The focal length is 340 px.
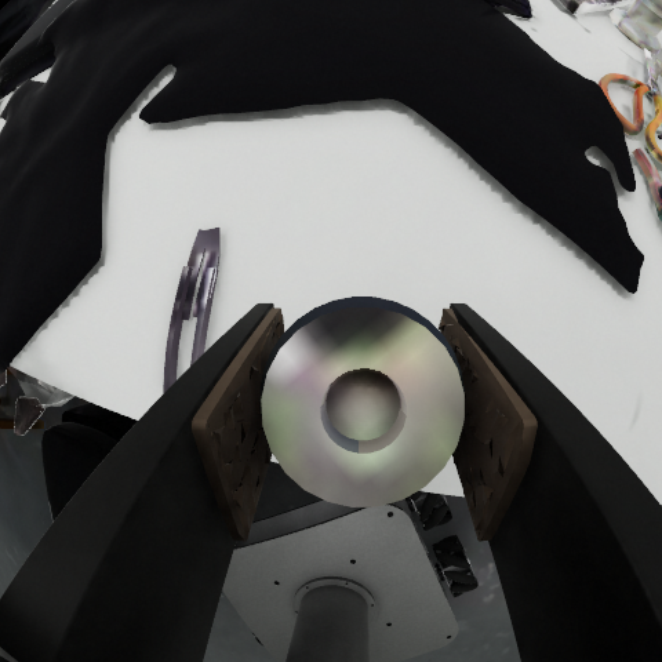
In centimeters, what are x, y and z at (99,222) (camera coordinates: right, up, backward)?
(-16.4, 7.9, -19.6)

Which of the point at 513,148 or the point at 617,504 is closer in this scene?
the point at 617,504

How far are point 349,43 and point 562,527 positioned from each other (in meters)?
0.27

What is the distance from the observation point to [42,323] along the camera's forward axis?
0.646 feet

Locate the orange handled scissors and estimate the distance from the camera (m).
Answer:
(651, 145), 0.163 m

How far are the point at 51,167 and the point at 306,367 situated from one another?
31.5 cm

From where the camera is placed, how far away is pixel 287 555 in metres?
0.61

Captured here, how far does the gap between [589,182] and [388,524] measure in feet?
2.17

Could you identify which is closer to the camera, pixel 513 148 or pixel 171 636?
pixel 171 636

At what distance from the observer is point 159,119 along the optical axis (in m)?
0.20

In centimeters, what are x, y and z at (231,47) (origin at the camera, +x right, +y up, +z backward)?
(-7.8, 21.6, -18.8)

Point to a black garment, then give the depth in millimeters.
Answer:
[15, 224], 198 millimeters

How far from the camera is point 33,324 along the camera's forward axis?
7.68 inches

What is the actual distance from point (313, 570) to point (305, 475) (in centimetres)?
74.7

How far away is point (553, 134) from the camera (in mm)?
164

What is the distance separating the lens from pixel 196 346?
18.0 cm

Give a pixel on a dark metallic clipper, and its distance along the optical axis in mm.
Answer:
(210, 240), 189 mm

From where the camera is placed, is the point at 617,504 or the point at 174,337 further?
the point at 174,337

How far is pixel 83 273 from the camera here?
19.3 cm

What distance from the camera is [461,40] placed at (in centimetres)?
17.4
